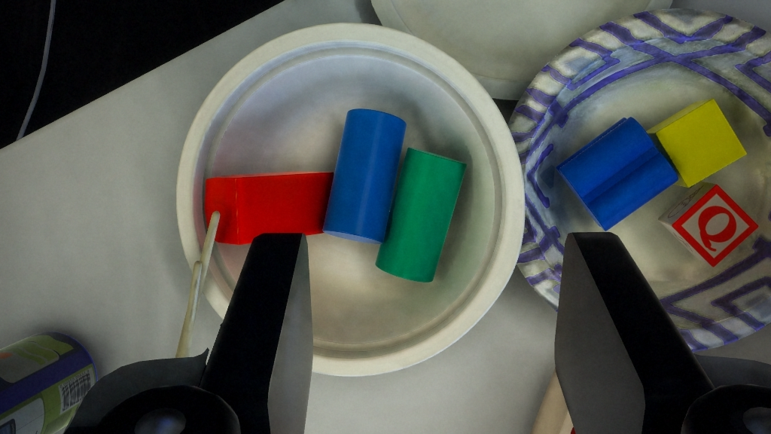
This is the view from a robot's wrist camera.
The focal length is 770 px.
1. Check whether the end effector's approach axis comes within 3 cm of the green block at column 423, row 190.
No.
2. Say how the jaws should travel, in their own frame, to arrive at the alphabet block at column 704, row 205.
Right 13.6 cm, down 8.2 cm and forward 22.2 cm.
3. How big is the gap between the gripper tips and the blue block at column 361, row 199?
~24.5 cm.
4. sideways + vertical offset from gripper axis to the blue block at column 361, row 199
Left 1.7 cm and down 8.2 cm.
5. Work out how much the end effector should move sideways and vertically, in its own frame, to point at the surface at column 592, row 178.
Right 8.5 cm and down 7.1 cm.
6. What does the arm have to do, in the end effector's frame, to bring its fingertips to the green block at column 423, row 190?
Right 1.1 cm, down 7.9 cm and forward 23.3 cm.
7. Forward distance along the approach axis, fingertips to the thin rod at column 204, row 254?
~20.6 cm.
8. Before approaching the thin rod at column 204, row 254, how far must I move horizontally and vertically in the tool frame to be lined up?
Left 8.5 cm and down 9.8 cm.
